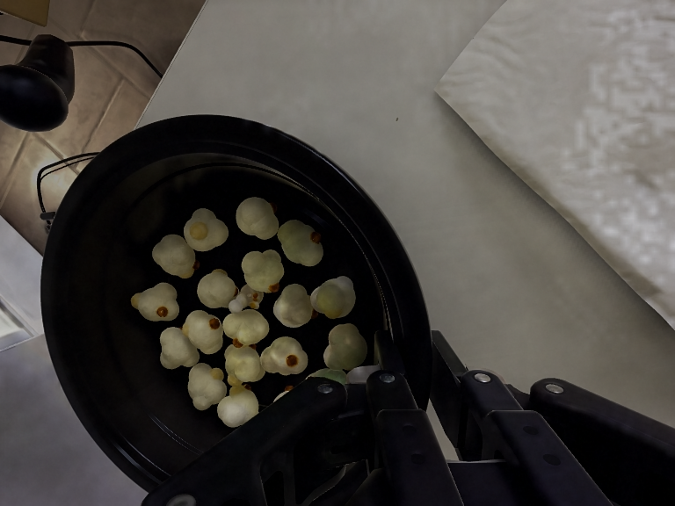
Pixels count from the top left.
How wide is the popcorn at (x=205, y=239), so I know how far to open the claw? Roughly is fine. About 2 cm
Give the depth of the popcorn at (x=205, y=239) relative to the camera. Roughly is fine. About 19 cm
